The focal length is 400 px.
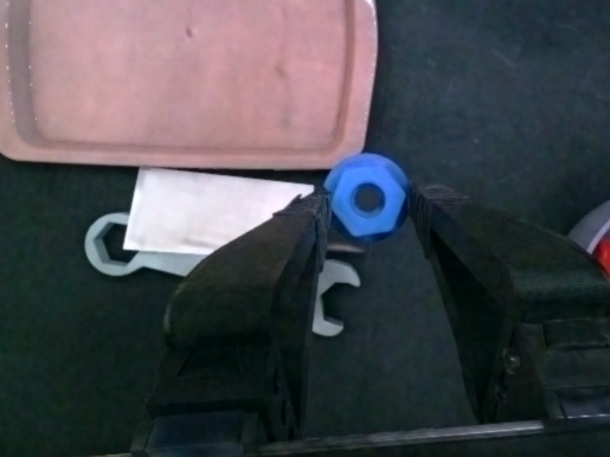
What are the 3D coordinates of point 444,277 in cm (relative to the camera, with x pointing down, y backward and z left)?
(1.4, -11.5, -4.2)

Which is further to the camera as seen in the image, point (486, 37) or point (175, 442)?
point (486, 37)

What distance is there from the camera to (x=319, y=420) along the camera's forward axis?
0.266 metres

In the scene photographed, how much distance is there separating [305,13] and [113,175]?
153 mm

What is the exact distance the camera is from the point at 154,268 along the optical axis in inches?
10.04

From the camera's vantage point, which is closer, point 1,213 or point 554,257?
point 554,257

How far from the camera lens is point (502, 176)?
234 millimetres

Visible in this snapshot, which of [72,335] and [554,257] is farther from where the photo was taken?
[72,335]

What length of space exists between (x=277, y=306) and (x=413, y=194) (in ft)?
0.239

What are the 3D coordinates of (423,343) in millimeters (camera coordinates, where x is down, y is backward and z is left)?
(72, -253, -76)

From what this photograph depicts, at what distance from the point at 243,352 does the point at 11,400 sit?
27.6 cm

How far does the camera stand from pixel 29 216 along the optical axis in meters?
0.271

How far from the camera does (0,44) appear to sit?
248 millimetres

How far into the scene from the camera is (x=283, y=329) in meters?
0.115

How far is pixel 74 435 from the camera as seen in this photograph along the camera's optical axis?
0.933 feet

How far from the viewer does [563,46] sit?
8.65 inches

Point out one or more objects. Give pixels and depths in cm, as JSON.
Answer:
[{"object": "blue toy nut", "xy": [347, 185], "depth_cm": 14.0}, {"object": "grey toy wrench", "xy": [114, 269], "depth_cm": 25.8}, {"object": "pink tray", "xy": [110, 39], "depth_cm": 24.9}]

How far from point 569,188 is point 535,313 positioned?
0.677 feet
